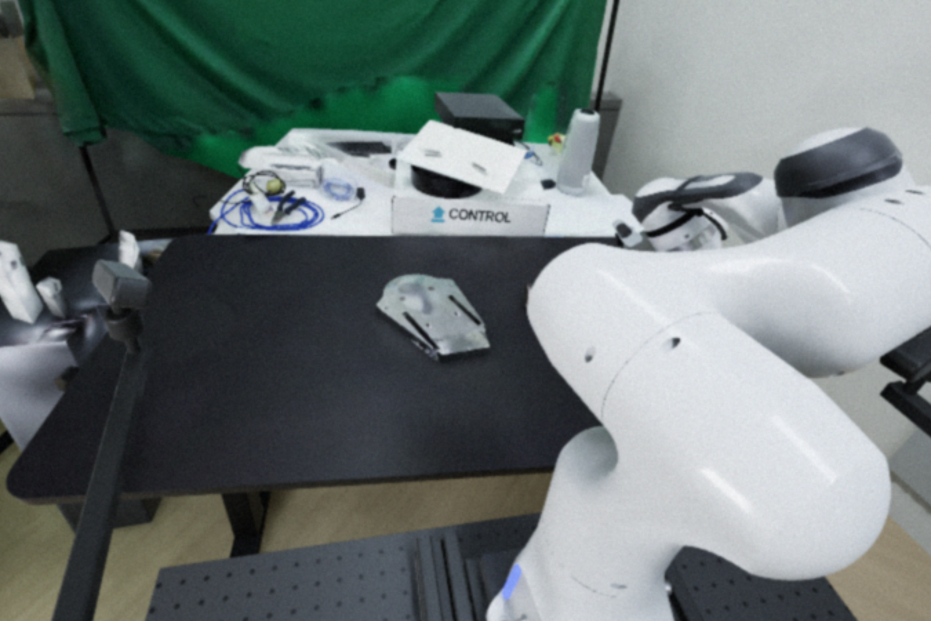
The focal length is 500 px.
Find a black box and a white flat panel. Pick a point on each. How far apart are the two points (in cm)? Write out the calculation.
Black box: at (506, 126), depth ≈ 144.3 cm
White flat panel: at (446, 153), depth ≈ 133.9 cm
Gap in the image plane ≈ 20.3 cm
Depth gap = 144.3 - 133.9 = 10.4 cm
Distance = √(gap in the image plane² + depth gap²) = √(20.3² + 10.4²) = 22.8 cm
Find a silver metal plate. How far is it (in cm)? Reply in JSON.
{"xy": [451, 315], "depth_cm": 101.1}
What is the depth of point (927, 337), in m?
0.513
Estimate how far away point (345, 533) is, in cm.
138.7
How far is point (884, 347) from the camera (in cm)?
33.5
